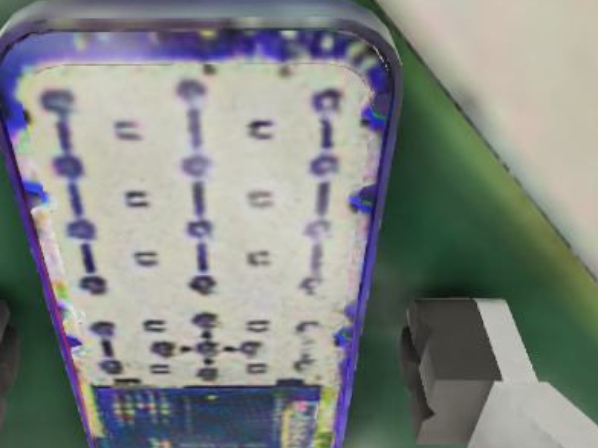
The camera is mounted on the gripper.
**Estimate the distance between the camera and the spot at <228, 16>.**
7.2cm

**Which one is closer to the lens, the spot at <106, 130> or the spot at <447, 260>, in this image?**
the spot at <106, 130>

**Would you say the circuit board at pixel <239, 127> lies more than 3.7cm from where the camera is?**
yep

**For this image, determine the depth of the spot at <406, 121>.**
9.4cm

**How far is it from the circuit board at pixel <239, 127> over to the spot at <228, 16>?**
1.4cm

